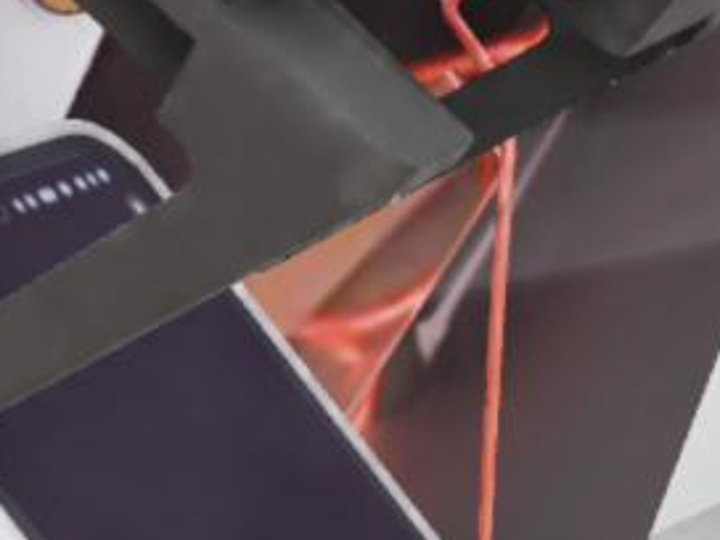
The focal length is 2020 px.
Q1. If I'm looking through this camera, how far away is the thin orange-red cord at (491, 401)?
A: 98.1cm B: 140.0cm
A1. A

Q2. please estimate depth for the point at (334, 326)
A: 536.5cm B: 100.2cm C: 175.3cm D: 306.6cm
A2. B

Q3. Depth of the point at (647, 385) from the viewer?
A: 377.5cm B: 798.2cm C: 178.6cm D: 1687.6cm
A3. C

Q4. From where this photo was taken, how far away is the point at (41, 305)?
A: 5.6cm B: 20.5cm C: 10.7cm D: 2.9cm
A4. B

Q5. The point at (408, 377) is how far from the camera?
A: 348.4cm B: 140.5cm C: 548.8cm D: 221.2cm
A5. B

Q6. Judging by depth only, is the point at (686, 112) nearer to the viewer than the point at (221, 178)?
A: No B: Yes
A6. A

